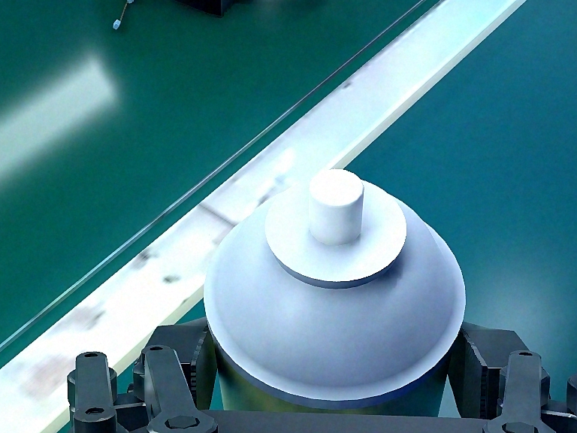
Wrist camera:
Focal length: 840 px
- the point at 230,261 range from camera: 0.20m
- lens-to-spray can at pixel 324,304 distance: 0.18m
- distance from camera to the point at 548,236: 0.48m
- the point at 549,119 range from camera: 0.55m
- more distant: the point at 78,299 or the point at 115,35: the point at 115,35
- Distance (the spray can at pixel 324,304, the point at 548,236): 0.33m
